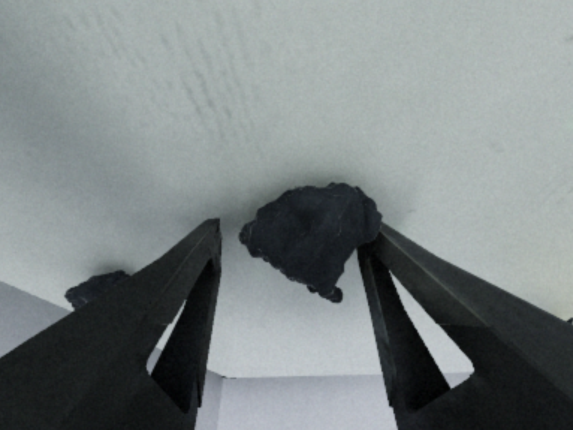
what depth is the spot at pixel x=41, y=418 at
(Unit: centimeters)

2.8 centimeters

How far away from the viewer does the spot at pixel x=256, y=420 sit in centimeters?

52.5 centimeters

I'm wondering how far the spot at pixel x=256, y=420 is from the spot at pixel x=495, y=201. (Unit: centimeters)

63.3 centimeters

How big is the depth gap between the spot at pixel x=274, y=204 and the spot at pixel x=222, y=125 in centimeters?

2.2 centimeters

